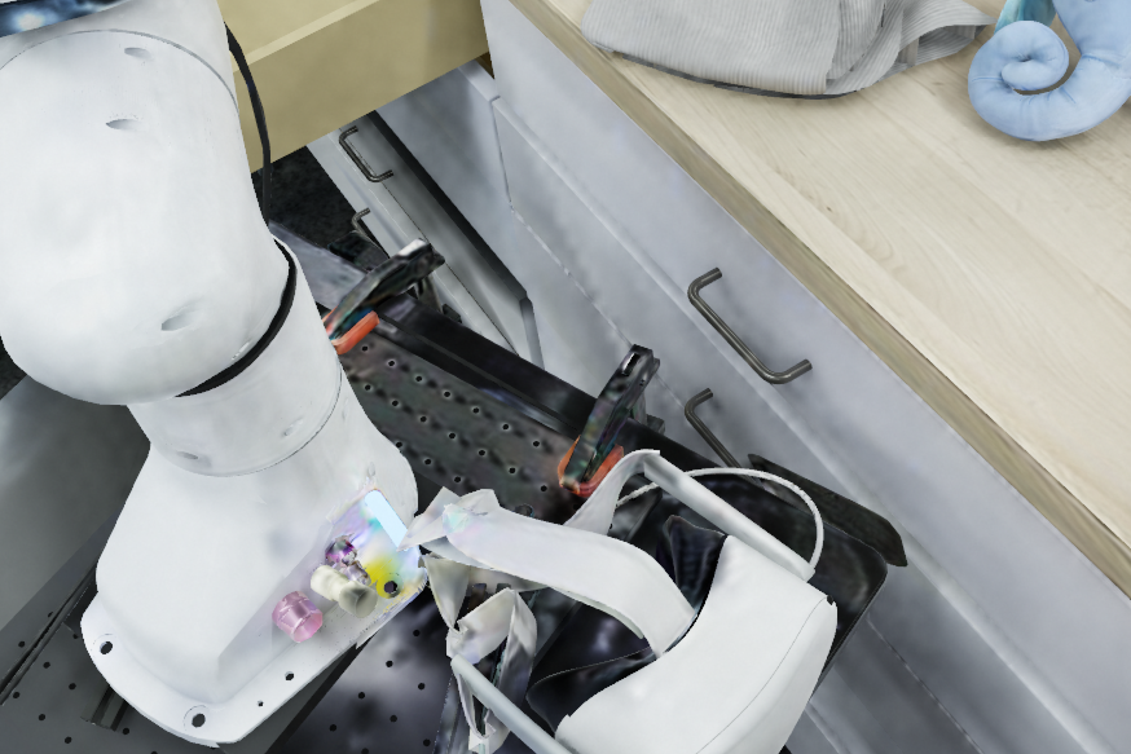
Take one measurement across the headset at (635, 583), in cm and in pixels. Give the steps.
True size ≈ 17.9 cm
Edge pixels: (519, 738), (706, 489)
Size in the image = √((706 − 519)² + (738 − 489)²) = 311 px
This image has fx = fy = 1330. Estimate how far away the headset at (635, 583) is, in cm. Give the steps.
Distance = focal length × true size / size in the image = 1330 × 17.9 / 311 = 76.5 cm
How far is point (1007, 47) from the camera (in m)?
0.814
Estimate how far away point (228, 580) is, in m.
0.722
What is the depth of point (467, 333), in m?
0.963
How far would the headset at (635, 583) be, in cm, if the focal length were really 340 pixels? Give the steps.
Distance = focal length × true size / size in the image = 340 × 17.9 / 311 = 19.6 cm
